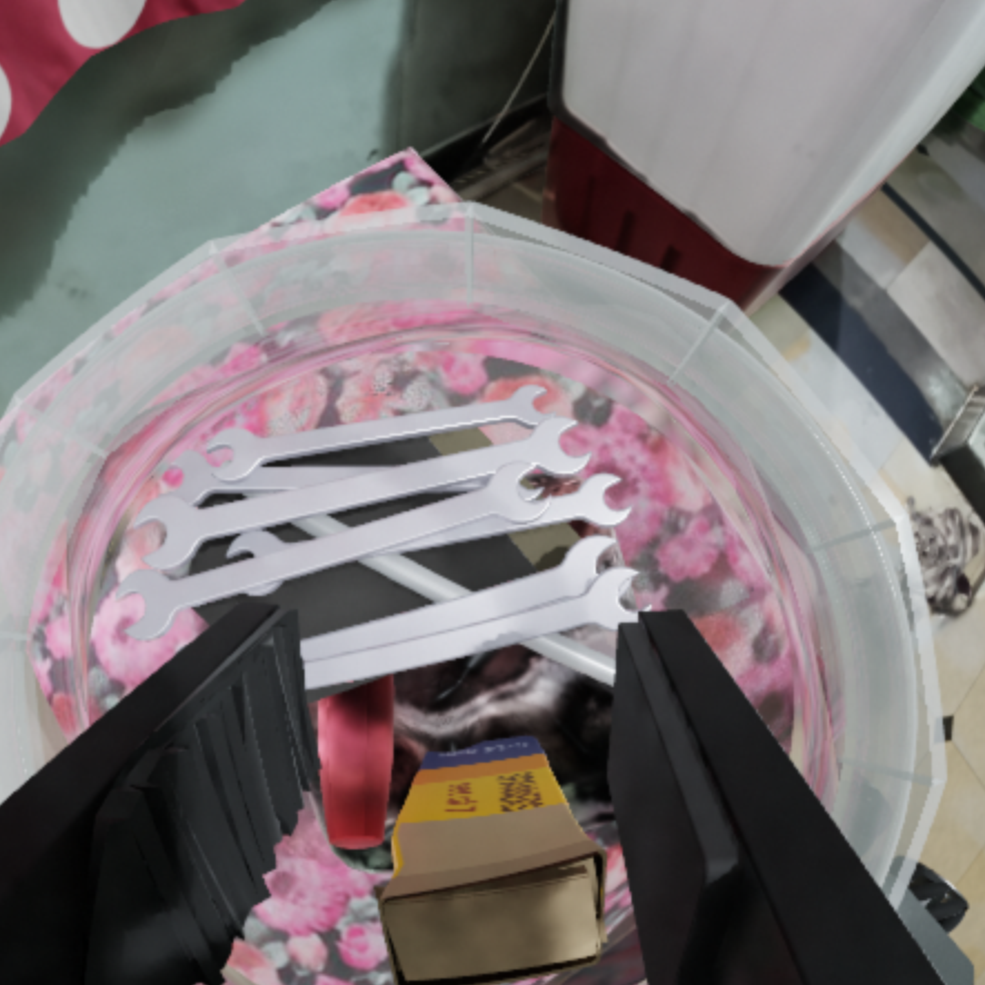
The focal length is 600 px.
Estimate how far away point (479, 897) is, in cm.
7.3
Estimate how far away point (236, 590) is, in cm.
10.6
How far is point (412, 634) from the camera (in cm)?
11.1
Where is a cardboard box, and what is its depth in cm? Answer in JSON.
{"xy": [479, 850], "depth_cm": 8.7}
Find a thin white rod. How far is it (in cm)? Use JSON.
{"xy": [399, 570], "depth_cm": 11.6}
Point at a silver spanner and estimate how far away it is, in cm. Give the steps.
Position in the image: (534, 585)
Edge pixels: (339, 653), (595, 561)
Span in the image = √((595 - 339)² + (653 - 561)²) = 272 px
Real span ≈ 5.3 cm
Distance from the camera = focal length × real span / span in the image = 600 × 5.3 / 272 = 11.7 cm
